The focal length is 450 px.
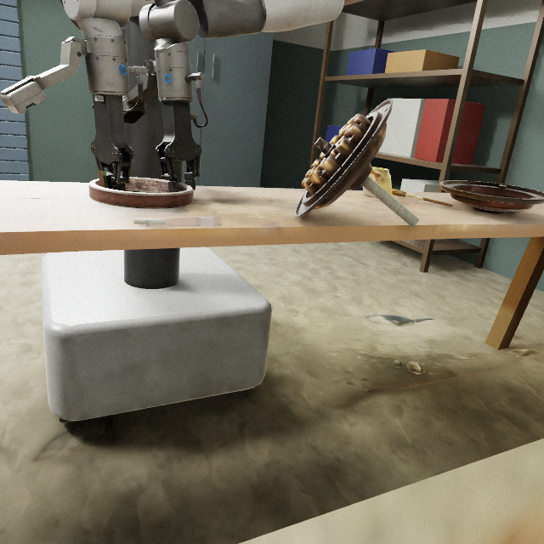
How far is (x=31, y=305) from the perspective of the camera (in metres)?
1.486

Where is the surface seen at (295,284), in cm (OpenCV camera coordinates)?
(10.0, 5.2, 193.2)

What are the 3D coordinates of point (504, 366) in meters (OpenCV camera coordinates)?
(0.723, 0.295, 1.410)

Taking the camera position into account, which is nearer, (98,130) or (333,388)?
(98,130)

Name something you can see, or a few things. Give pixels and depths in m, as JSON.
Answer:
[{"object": "brown round cover", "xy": [469, 190], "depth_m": 1.073}, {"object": "fan stator", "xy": [337, 173], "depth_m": 0.638}, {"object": "large round ring", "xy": [119, 199], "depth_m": 0.666}, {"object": "clear plastic tube", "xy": [202, 223], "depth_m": 0.602}]

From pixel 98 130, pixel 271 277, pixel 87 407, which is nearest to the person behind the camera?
pixel 98 130

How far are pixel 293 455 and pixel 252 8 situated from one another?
2.806 ft

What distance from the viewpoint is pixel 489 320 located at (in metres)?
1.758

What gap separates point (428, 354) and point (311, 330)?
1.246 ft

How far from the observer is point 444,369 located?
135.7 cm

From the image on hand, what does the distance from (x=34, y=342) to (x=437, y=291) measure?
5.262ft

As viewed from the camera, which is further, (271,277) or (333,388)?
(271,277)

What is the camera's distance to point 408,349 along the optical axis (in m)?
1.455

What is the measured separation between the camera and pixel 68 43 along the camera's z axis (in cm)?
59.7

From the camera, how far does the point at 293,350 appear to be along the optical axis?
1.373 m

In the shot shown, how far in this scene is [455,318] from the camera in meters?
1.748

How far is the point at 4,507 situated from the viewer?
0.757 m

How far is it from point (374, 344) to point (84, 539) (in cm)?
99.4
